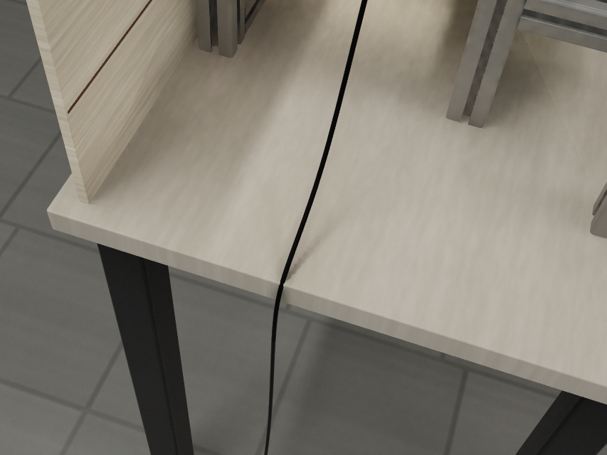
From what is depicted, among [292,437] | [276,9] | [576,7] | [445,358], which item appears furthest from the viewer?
[445,358]

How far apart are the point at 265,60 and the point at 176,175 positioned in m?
0.183

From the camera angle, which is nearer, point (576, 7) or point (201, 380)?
point (576, 7)

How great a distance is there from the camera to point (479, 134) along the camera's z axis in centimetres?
81.4

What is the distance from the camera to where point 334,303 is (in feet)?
2.263

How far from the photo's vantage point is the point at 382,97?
838 millimetres

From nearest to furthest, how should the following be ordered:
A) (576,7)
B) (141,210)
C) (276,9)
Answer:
(576,7)
(141,210)
(276,9)

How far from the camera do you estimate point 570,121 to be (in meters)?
0.833

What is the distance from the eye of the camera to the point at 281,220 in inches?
28.90

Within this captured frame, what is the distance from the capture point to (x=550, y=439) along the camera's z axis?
0.803 m

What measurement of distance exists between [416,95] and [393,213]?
0.163 meters

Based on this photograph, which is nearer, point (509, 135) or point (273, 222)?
point (273, 222)

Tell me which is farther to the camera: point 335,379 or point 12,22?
point 12,22

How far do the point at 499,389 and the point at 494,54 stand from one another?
2.838ft

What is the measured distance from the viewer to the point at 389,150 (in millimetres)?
794

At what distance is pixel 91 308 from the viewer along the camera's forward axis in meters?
1.508

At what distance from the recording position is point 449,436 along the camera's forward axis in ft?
4.579

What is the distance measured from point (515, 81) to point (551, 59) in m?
0.062

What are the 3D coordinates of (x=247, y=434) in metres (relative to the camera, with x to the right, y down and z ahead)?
(-0.095, 0.354, 1.379)

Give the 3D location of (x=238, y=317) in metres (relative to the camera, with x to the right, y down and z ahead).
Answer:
(-0.122, 0.169, 1.515)

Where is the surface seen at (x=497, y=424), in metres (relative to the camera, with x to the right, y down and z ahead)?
(0.344, 0.349, 1.415)

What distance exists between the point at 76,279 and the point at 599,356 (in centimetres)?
111.1

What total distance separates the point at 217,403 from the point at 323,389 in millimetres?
189
